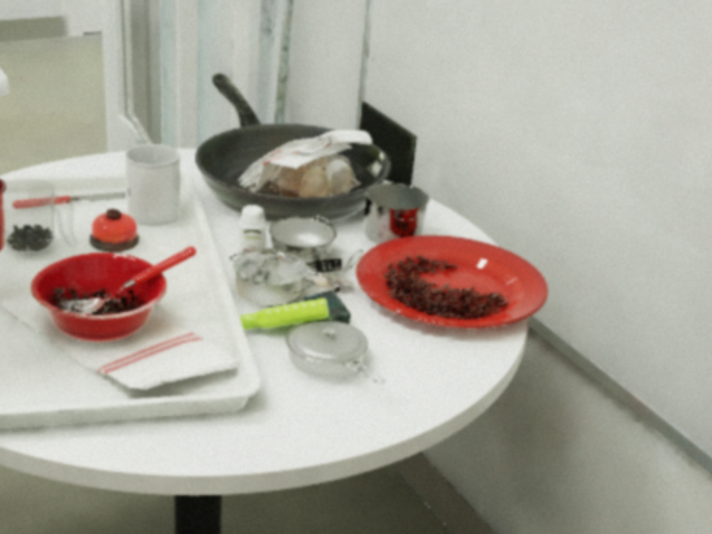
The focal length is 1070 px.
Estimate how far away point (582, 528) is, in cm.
174.7
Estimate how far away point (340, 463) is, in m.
1.15
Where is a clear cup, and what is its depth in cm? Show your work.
Position in the image: (36, 230)
Edge pixels: (37, 178), (41, 252)
Size in the image = √((41 - 37)² + (252 - 178)²) = 74 px
Real size ≈ 10.8 cm
Distance = focal length · real size / size in the image = 1070 · 10.8 / 74 = 156.2 cm
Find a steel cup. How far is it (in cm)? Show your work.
Position in the image: (393, 218)
Edge pixels: (364, 212), (424, 215)
Size in the image = √((424 - 364)² + (215 - 212)²) = 60 px
Real size ≈ 8.7 cm
Distance = focal length · real size / size in the image = 1070 · 8.7 / 60 = 155.2 cm
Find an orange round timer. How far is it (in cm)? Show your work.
Position in the image: (123, 233)
Edge pixels: (91, 229), (138, 229)
Size in the image = 138 - 91 = 47 px
Real size ≈ 6.5 cm
Distance = focal length · real size / size in the image = 1070 · 6.5 / 47 = 148.0 cm
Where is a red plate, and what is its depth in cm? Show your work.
Position in the image: (473, 256)
Edge pixels: (356, 268), (547, 295)
Size in the image = √((547 - 356)² + (295 - 268)²) = 193 px
Real size ≈ 25.8 cm
Distance = focal length · real size / size in the image = 1070 · 25.8 / 193 = 143.0 cm
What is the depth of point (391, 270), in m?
1.49
